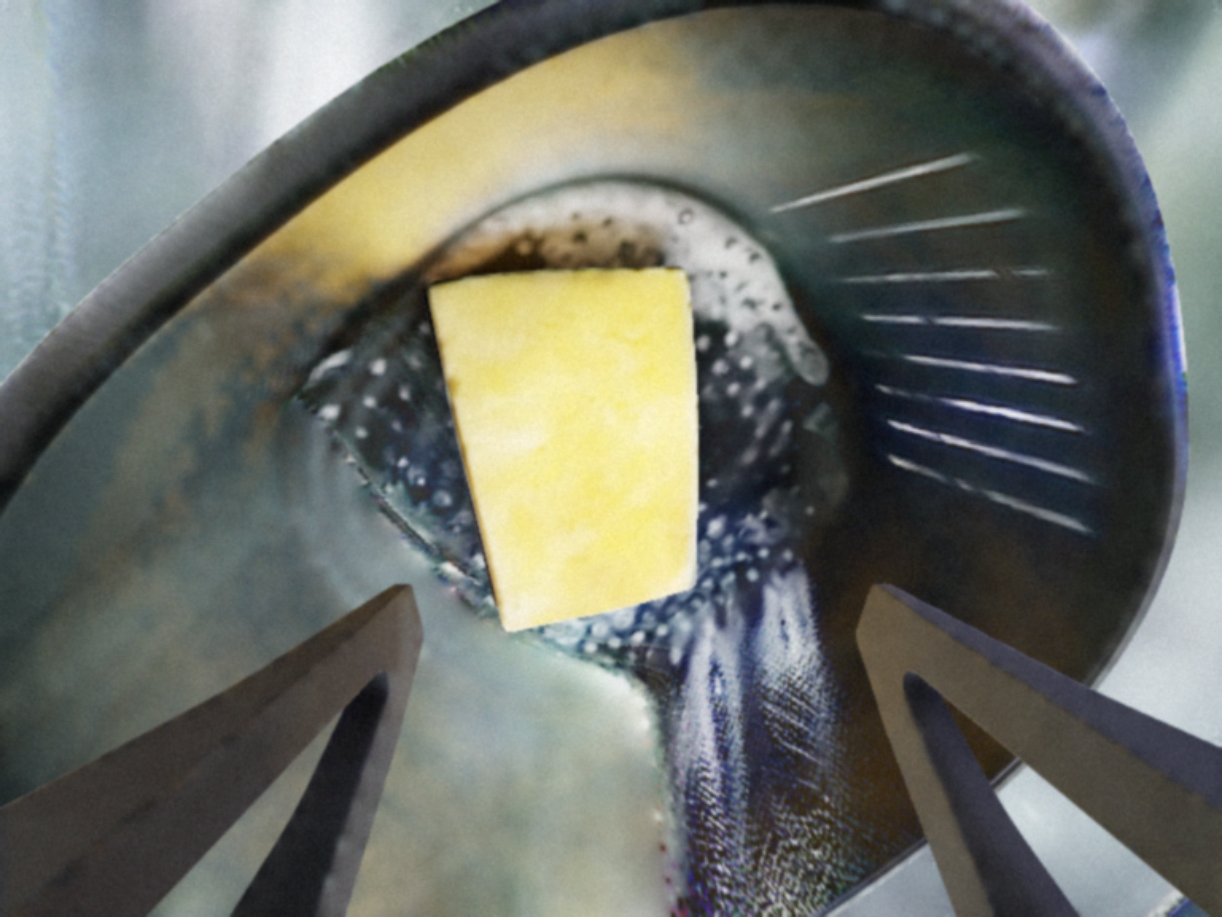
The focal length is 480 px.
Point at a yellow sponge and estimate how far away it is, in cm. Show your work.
Location: (597, 507)
Edge pixels: (552, 269), (621, 608)
Size in the image = sqrt((621 - 552)^2 + (608 - 269)^2) = 346 px
Physical size: about 11.2 cm
Distance = focal length * physical size / size in the image = 480 * 11.2 / 346 = 15.5 cm
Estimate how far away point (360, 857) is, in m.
0.073
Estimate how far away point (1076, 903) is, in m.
0.153
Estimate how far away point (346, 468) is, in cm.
16.0
